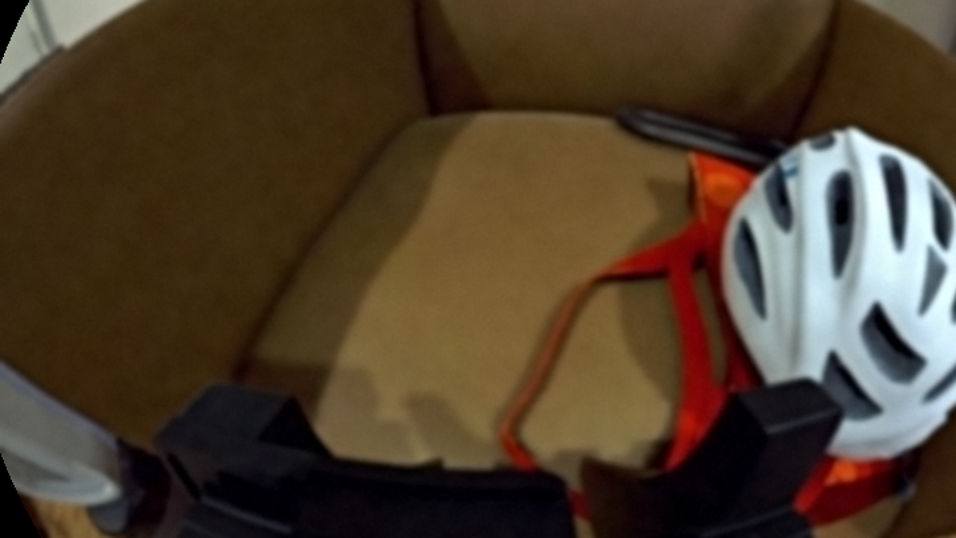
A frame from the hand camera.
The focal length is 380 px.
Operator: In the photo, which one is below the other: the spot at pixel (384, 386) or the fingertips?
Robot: The fingertips.
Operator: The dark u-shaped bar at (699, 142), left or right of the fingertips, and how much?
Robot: Right by 20.6 cm.
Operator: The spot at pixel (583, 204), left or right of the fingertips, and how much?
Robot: Right by 6.2 cm.
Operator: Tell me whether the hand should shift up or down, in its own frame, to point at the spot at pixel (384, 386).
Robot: Down.
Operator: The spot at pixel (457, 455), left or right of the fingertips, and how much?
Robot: Left by 2.9 cm.
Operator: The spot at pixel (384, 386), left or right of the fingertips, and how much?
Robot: Left by 7.8 cm.
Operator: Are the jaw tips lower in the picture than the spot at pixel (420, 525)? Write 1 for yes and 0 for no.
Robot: 0.
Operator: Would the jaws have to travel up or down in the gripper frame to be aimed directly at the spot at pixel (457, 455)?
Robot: Down.
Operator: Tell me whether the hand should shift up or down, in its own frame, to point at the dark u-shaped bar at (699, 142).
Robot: Up.
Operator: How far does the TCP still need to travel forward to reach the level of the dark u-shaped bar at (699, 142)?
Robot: About 27.3 cm.
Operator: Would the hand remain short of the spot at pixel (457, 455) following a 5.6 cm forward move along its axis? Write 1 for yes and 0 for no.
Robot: 0
